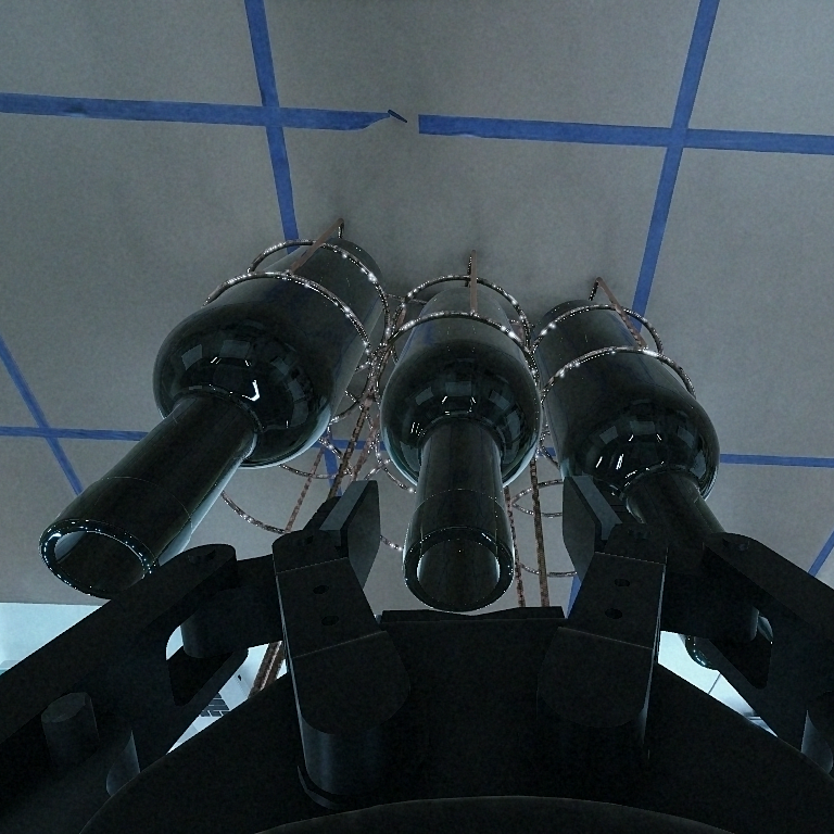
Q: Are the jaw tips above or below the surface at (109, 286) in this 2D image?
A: below
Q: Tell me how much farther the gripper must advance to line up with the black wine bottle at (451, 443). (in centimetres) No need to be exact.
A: 2 centimetres
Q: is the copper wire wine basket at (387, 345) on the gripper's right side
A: nope
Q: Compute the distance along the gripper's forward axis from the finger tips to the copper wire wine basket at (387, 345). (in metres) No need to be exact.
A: 0.11 metres
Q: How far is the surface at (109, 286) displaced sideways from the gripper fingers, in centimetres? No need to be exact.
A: 25 centimetres left
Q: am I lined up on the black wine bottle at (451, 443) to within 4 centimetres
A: yep
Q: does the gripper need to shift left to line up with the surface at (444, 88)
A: yep
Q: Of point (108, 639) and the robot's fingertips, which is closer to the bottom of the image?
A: point (108, 639)
